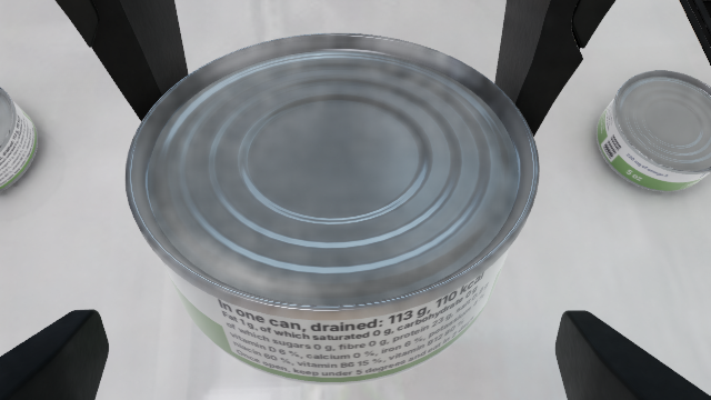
Of the tuna can at (292, 168) and pixel (362, 272), nearest the camera position is pixel (362, 272).
Pixel (529, 37) is at a depth of 0.113m.
The distance between the lens and pixel (28, 311) is 0.328m.
For pixel (46, 365) versus pixel (388, 217), the deeper object is pixel (388, 217).
